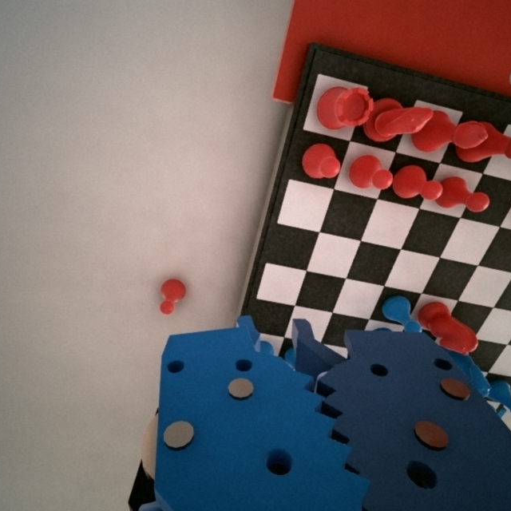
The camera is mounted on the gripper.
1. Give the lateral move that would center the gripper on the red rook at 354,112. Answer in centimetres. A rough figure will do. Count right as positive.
4
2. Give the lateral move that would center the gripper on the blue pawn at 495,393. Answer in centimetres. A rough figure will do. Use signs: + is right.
15
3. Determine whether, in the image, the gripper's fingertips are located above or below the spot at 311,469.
Above.
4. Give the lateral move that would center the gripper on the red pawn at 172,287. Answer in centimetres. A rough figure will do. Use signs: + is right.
-4
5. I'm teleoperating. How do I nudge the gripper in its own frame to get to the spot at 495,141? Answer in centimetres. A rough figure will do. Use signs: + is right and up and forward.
(9, 7, 3)
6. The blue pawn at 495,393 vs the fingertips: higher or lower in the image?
Lower.
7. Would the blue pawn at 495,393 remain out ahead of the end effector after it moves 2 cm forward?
Yes.
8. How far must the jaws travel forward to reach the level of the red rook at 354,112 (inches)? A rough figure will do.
1
